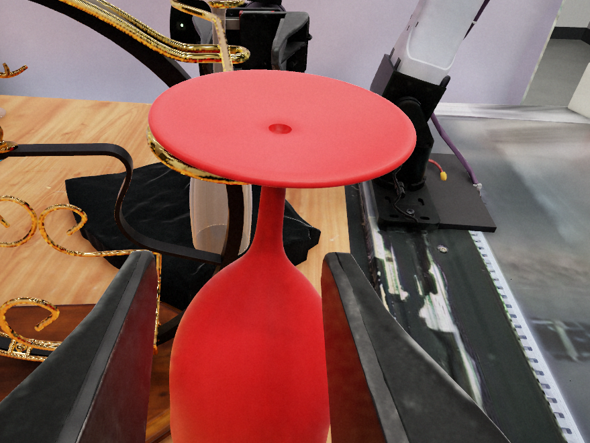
(1) what's the side-to-side gap from the fingers to the red wine glass at pixel [276, 360]
Solution: right 0.012m
(2) My fingers vs the spot at [476, 300]: how far apart, left to right?
Solution: right 0.226m
(3) How far is it, along the gripper's heading, from the fingertips to the red wine glass at pixel [276, 360]?
Solution: 0.011m
